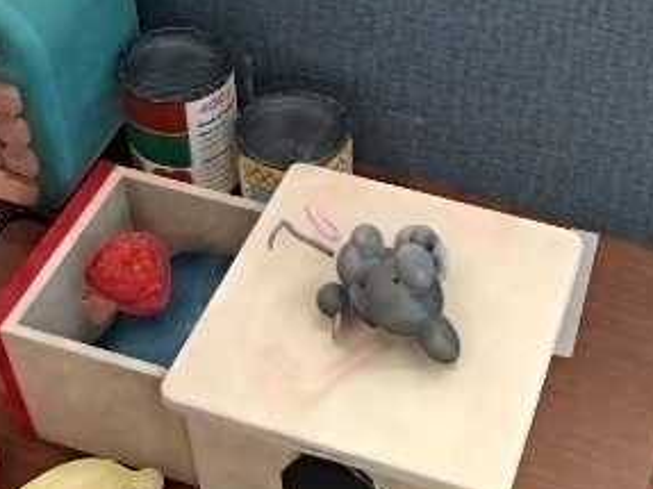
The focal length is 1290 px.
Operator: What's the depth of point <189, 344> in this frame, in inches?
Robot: Approximately 22.0 inches.
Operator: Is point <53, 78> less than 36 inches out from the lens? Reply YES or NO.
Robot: YES.
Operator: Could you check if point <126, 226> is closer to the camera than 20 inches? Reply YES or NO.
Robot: NO.
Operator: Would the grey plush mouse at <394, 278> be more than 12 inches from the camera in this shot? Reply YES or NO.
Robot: YES.
